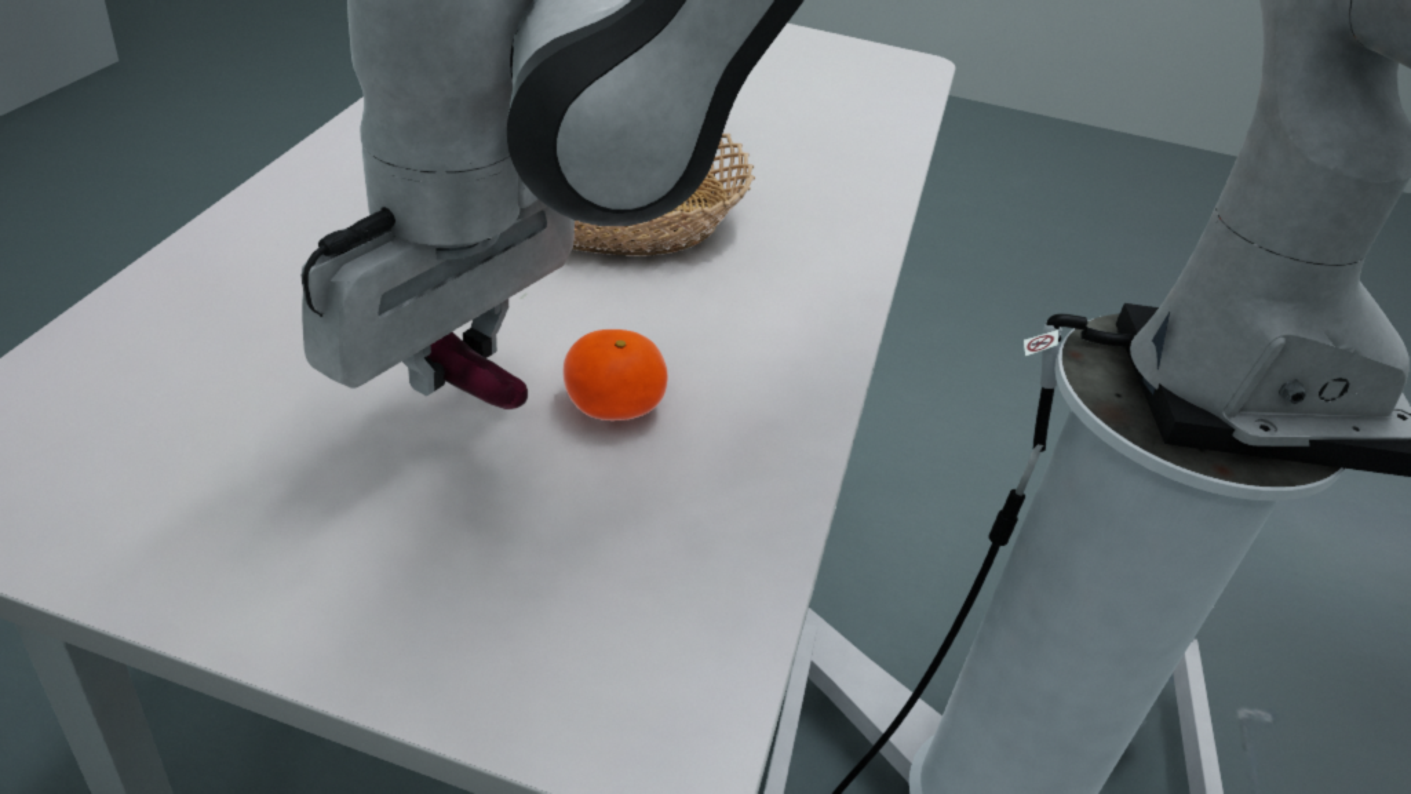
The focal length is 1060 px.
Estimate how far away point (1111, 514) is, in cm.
90.5
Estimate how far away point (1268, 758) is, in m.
1.508
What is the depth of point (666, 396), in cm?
79.6
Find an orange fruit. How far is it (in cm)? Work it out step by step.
Position in the image: (598, 385)
Endpoints: (563, 374), (668, 374)
Size in pixels = 668 − 563 = 105 px
Real size ≈ 7.4 cm
Depth = focal length × real size ÷ size in pixels = 1060 × 7.4 ÷ 105 = 74.7 cm
